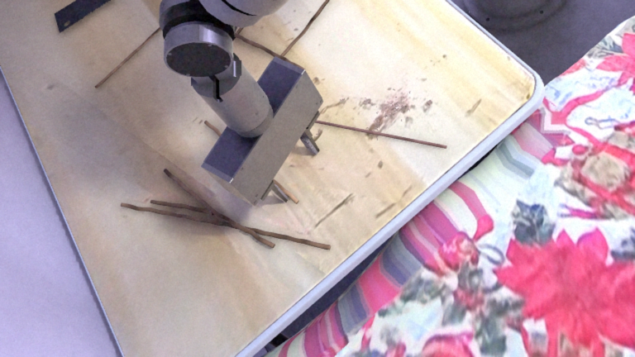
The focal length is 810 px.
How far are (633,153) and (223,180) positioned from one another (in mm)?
437

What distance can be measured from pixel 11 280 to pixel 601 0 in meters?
0.98

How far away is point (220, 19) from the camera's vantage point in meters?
0.70

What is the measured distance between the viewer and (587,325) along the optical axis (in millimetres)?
825

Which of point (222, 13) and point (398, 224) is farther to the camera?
point (398, 224)

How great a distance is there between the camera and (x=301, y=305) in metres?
0.93

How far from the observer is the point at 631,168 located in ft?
2.83

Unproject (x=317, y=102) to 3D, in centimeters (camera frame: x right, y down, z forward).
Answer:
(0.0, -8.6, 92.2)

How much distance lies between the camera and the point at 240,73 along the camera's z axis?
0.77 metres

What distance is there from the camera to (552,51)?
131.1cm

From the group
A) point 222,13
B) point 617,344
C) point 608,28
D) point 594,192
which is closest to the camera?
point 222,13

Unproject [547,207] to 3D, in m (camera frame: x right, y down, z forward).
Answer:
(0.252, 0.032, 0.890)

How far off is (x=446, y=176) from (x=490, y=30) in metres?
0.55

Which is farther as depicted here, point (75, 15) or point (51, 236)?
point (75, 15)

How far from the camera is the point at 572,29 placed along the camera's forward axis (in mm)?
1314

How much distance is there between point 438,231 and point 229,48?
1.125 feet

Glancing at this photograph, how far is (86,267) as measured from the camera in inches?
43.22
